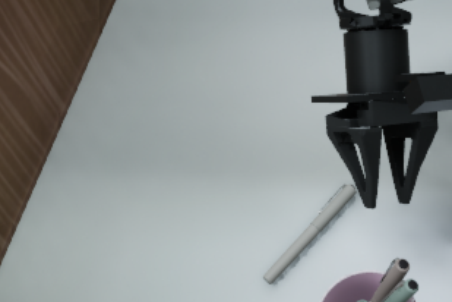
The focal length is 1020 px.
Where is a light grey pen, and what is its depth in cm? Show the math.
Pixel: (302, 245)
Edge pixels: (266, 281), (316, 227)
Span in the image = sqrt((316 - 266)^2 + (281 - 227)^2) = 74 px
True span: about 7.7 cm
Distance = focal length * true span / span in the image = 1020 * 7.7 / 74 = 106.1 cm
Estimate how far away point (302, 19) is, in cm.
128.2
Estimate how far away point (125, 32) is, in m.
1.33
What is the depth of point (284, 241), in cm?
109.0
